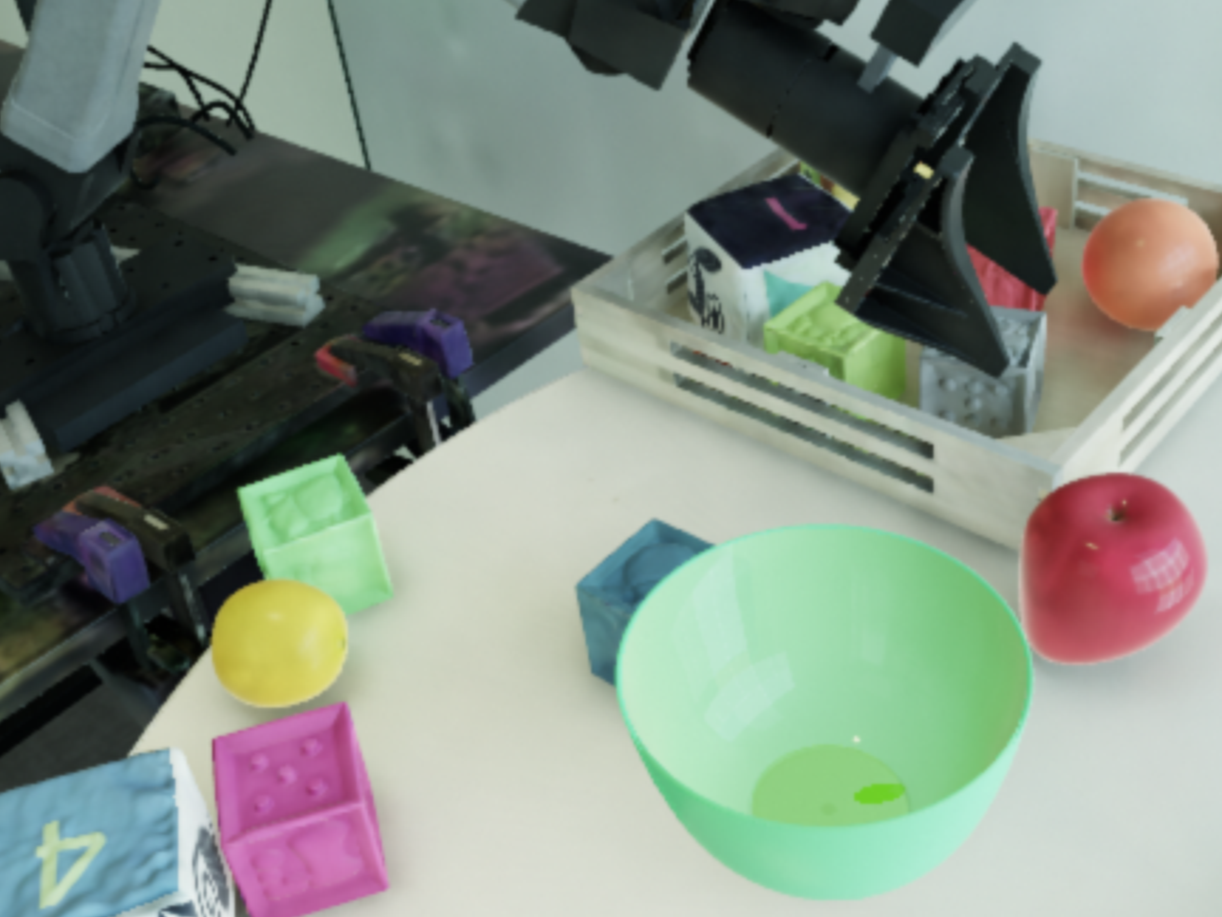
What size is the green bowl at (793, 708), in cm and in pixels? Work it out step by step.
Actual size ≈ 15.3 cm
Edge pixels: (636, 611), (998, 792)
Size in the image = √((998 - 636)² + (792 - 611)²) = 405 px
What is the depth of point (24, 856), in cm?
52.9
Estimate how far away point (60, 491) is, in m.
0.881
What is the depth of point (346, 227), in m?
1.149
